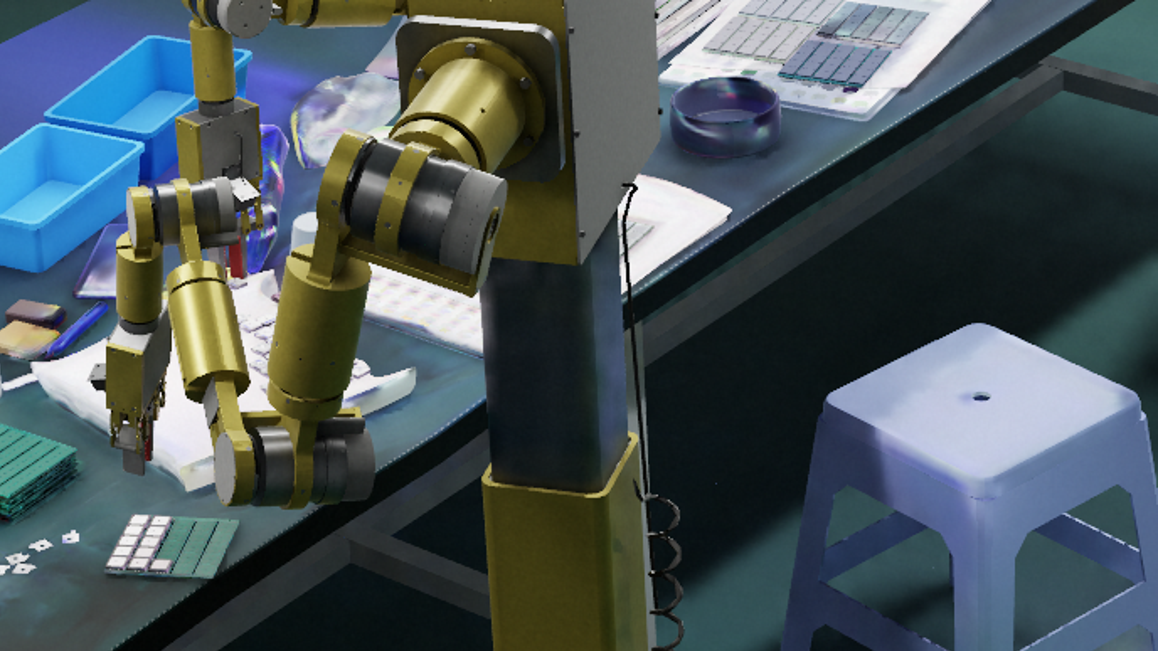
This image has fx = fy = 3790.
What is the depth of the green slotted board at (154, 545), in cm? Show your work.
True span ~ 12.0 cm
Edge pixels: (116, 543), (226, 549)
Apparent span = sqrt((226 - 116)**2 + (549 - 543)**2) = 110 px
Depth = focal length * true span / apparent span = 3790 * 12.0 / 110 = 413.5 cm
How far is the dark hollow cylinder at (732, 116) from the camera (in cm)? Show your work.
True span ~ 14.1 cm
Edge pixels: (669, 116), (780, 116)
Apparent span = 780 - 669 = 111 px
Depth = focal length * true span / apparent span = 3790 * 14.1 / 111 = 481.4 cm
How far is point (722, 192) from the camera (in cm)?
473.8
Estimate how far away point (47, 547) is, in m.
4.08
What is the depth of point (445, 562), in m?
5.11
